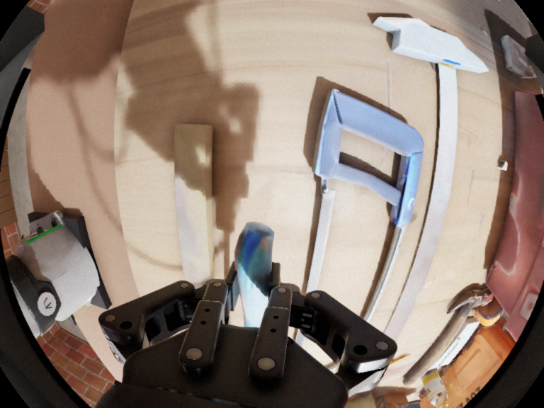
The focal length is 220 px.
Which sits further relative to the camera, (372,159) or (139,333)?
(372,159)

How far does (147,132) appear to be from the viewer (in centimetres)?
20.5

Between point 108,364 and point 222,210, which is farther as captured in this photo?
point 108,364

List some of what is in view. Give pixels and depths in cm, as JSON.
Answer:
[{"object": "long tan bar", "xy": [189, 158], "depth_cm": 19.1}, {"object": "hacksaw", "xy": [360, 115], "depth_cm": 17.1}]

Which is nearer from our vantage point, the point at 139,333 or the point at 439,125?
the point at 139,333

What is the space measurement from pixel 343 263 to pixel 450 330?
291mm

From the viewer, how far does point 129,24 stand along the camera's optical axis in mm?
166

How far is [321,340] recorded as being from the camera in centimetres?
10.0

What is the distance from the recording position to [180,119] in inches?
7.90

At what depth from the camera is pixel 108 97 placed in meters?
0.20

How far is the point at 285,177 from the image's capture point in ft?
0.70

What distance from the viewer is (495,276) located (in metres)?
0.22

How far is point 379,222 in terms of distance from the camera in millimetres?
222

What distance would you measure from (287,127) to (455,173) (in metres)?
0.22

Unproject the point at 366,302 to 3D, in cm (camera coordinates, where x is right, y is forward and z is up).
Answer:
(12.5, 25.1, -13.0)

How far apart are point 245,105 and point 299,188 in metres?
0.10

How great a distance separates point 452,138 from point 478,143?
0.06 m

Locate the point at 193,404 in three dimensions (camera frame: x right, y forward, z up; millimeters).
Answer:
(-15, 27, -37)
